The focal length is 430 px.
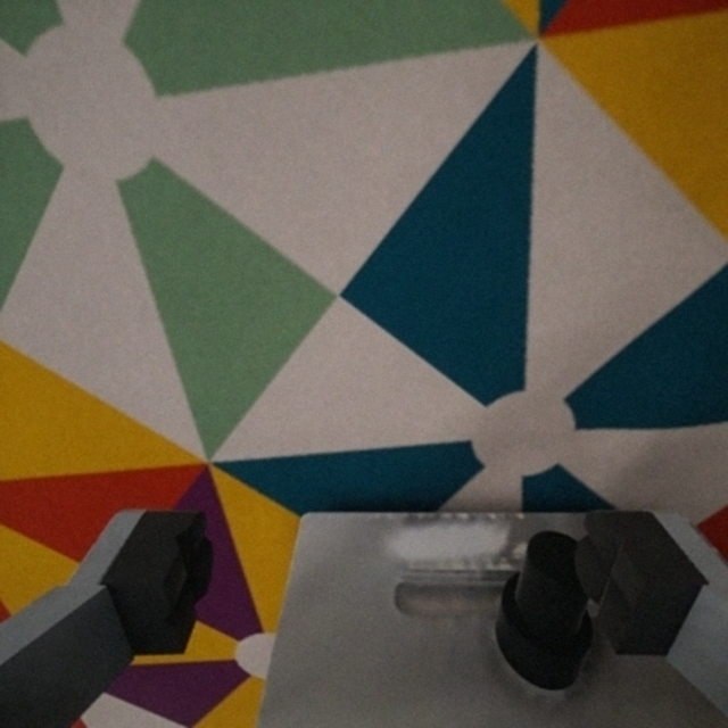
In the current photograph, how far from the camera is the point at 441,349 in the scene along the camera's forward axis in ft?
0.53

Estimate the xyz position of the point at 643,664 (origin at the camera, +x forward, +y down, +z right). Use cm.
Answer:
(12.5, 8.7, 8.1)

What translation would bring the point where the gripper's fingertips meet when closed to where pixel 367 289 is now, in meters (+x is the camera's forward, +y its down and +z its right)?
(0.068, -0.059, -0.005)

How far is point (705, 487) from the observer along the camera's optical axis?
0.603ft

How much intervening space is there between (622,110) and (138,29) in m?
0.14

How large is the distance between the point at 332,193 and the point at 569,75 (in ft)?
0.25

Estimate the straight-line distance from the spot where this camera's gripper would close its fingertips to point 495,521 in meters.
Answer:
0.11

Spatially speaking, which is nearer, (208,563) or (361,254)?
(208,563)

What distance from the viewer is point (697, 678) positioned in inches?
2.66

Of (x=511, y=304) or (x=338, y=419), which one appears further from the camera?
(x=338, y=419)

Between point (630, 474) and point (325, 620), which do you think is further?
point (630, 474)

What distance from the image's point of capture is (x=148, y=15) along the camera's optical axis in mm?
122

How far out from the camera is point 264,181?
14.0 cm

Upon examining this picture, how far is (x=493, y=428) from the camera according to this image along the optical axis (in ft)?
0.58

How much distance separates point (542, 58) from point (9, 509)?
0.28 metres

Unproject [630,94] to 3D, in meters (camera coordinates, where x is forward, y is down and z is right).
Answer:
(0.127, -0.080, 0.079)

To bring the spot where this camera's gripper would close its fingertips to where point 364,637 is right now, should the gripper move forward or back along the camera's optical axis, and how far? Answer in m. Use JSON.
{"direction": "forward", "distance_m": 0.049}

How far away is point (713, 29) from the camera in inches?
4.74

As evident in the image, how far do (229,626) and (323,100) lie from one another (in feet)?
0.82

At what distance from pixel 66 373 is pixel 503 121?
0.18m

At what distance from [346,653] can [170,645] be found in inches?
3.02

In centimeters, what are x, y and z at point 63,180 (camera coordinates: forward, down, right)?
(14.1, -6.0, -9.9)

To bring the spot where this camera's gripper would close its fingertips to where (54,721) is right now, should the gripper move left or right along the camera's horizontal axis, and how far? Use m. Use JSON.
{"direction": "left", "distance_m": 0.050}

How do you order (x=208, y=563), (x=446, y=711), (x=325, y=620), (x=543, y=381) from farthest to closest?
(x=543, y=381)
(x=325, y=620)
(x=446, y=711)
(x=208, y=563)

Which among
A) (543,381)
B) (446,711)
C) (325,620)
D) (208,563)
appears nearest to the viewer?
(208,563)

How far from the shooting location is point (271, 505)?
19.6cm

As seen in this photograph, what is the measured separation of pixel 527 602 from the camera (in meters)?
0.12
